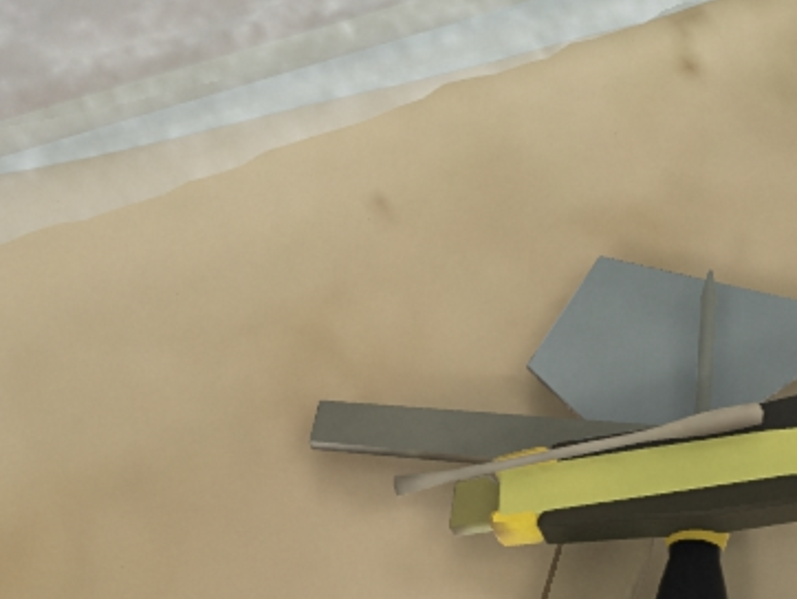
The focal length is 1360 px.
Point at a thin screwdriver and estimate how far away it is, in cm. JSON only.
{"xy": [692, 423], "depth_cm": 43.6}
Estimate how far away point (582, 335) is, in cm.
50.3
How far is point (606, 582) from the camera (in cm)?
44.5
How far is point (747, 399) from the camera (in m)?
0.483
